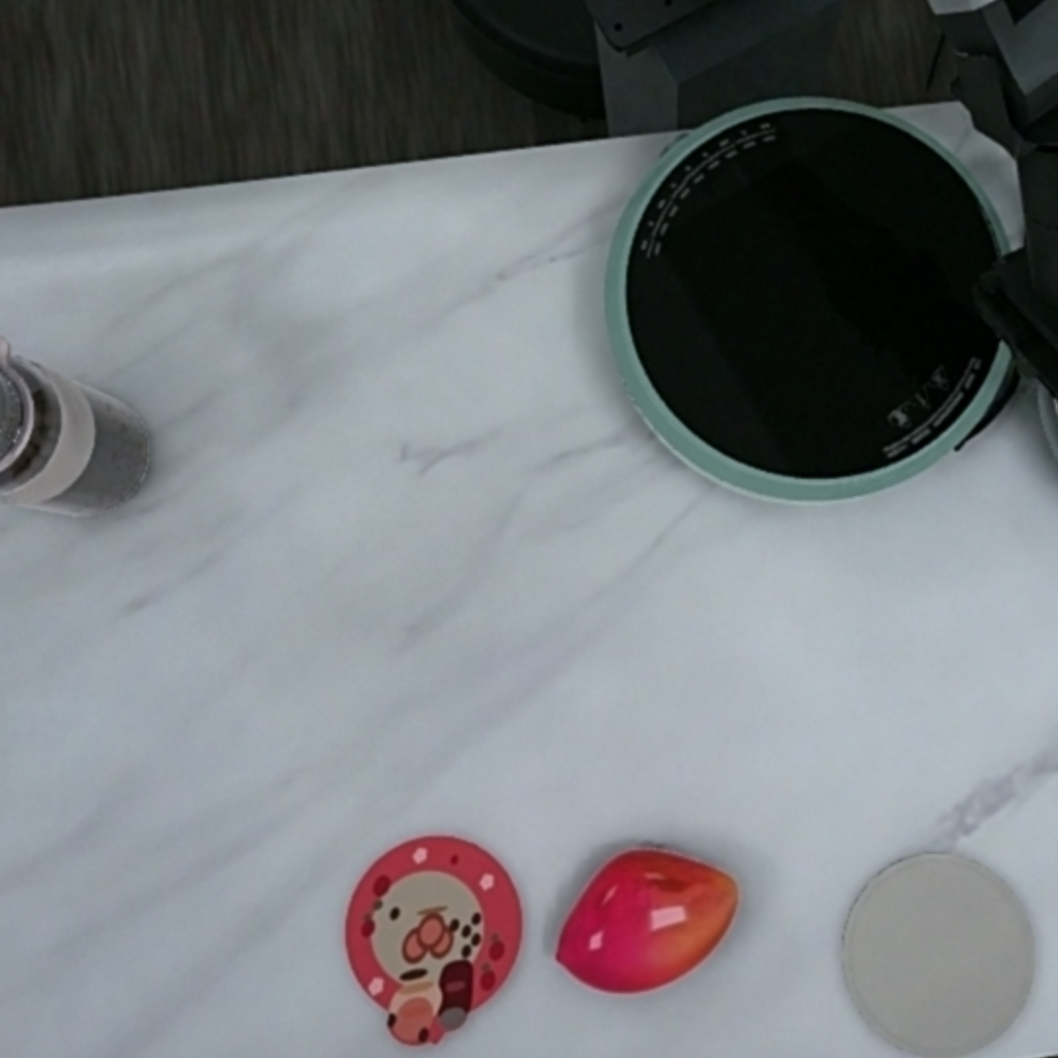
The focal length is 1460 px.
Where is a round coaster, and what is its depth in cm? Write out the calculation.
Position in the image: (970, 939)
Edges: (938, 852), (938, 1057)
Size in pixels = 1057 - 852 = 205 px
True size: about 12.3 cm
Depth = focal length * true size / size in pixels = 1460 * 12.3 / 205 = 87.6 cm
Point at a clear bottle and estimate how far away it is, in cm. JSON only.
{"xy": [91, 448], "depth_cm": 86.6}
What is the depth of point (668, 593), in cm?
96.7
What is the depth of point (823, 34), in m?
1.107
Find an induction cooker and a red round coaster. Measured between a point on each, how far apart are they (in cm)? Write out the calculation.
Induction cooker: pixel (799, 393), depth: about 92.4 cm
Red round coaster: pixel (452, 913), depth: about 92.0 cm
Difference in the image plane: about 39.4 cm
Depth difference = 92.4 - 92.0 = 0.4 cm
Straight-line distance = sqrt(difference in the image plane^2 + depth difference^2) = sqrt(39.4^2 + 0.4^2) = 39.4 cm
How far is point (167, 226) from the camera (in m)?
1.008
